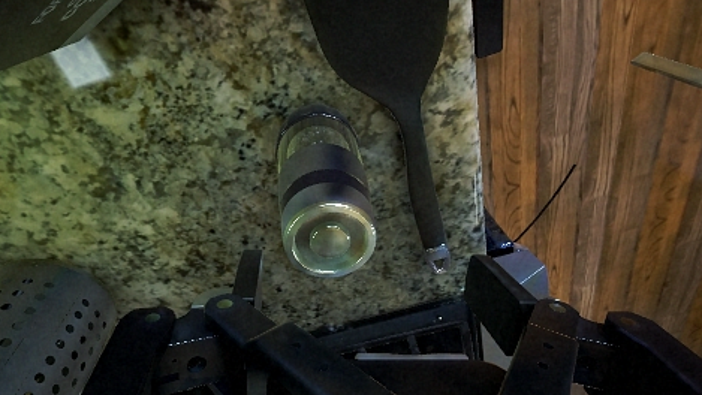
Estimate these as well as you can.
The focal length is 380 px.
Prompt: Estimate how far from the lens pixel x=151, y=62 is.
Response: The camera is 26.3 centimetres from pixel x=151, y=62.

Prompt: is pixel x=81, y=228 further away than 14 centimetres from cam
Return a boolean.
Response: true

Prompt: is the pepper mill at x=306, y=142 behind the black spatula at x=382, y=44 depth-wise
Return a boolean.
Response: false

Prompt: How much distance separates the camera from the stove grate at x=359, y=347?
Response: 44.3 centimetres, roughly.

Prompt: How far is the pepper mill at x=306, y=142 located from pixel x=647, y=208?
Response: Best guess: 187.2 centimetres.

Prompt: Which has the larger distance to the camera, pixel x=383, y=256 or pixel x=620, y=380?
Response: Pixel x=383, y=256, by depth.

